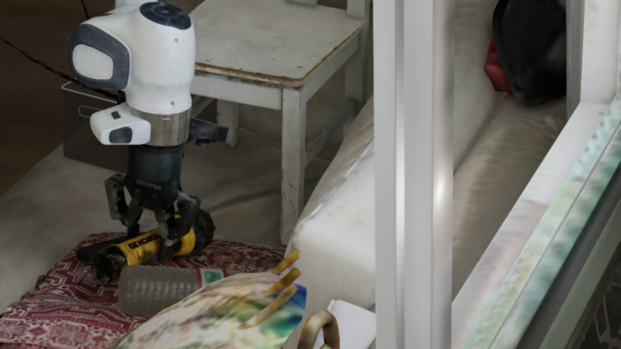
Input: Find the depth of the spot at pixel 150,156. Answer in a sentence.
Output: The distance between the camera and the spot at pixel 150,156 comes out to 2.51 m.
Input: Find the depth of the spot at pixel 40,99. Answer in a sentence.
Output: The distance between the camera and the spot at pixel 40,99 comes out to 4.40 m.
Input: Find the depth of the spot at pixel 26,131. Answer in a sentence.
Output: The distance between the camera and the spot at pixel 26,131 comes out to 4.24 m.
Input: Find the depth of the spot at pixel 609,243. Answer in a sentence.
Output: The distance between the camera and the spot at pixel 609,243 comes out to 1.94 m.
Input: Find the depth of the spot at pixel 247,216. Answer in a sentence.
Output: The distance between the camera and the spot at pixel 247,216 comes out to 3.04 m.
